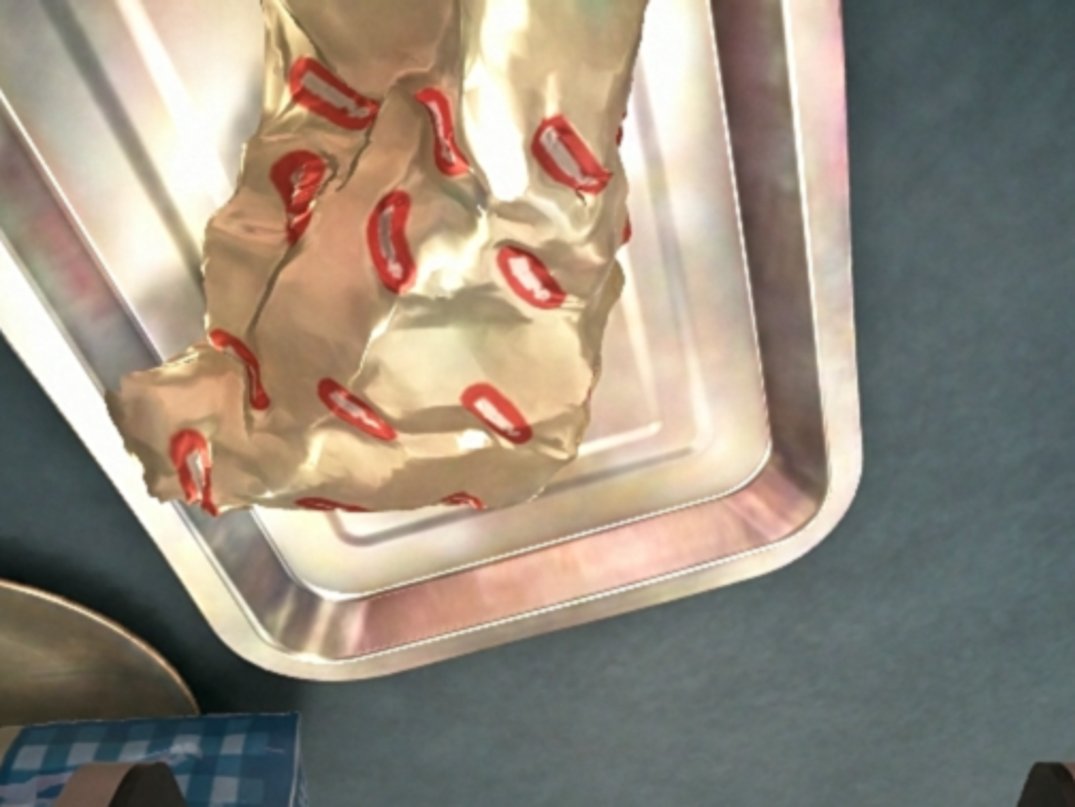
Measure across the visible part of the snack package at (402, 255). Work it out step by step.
Real span ~ 8.5 cm
Endpoints: (200, 239), (624, 274)
Span in pixels = sqrt((624 - 200)**2 + (274 - 239)**2) = 425 px
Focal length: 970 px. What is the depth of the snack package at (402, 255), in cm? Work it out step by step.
Depth = focal length * real span / span in pixels = 970 * 8.5 / 425 = 19.4 cm
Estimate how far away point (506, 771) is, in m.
0.35
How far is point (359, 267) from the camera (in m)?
0.18
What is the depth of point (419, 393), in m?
0.20
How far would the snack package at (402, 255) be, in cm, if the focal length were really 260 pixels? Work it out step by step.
Depth = focal length * real span / span in pixels = 260 * 8.5 / 425 = 5.2 cm
